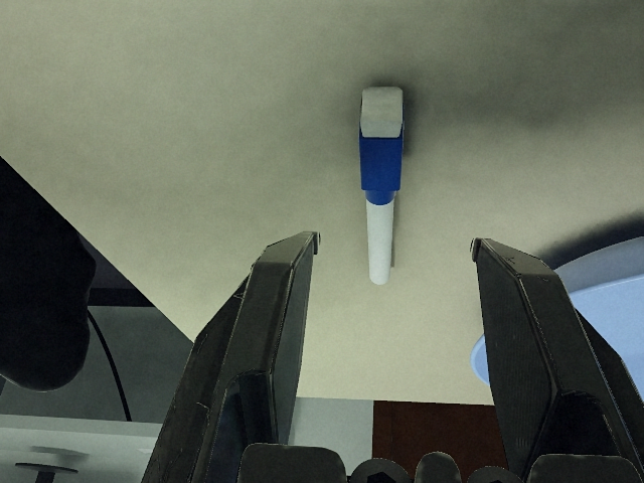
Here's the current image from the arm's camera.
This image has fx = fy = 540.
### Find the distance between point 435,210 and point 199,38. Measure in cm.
Straight line: 9.8 cm.

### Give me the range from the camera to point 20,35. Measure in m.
It's about 0.135 m away.

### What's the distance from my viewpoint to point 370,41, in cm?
The camera is 12.8 cm from point 370,41.

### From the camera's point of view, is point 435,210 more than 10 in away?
No.

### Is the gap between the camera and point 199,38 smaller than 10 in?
Yes.

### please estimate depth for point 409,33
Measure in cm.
Estimated at 12.5 cm.

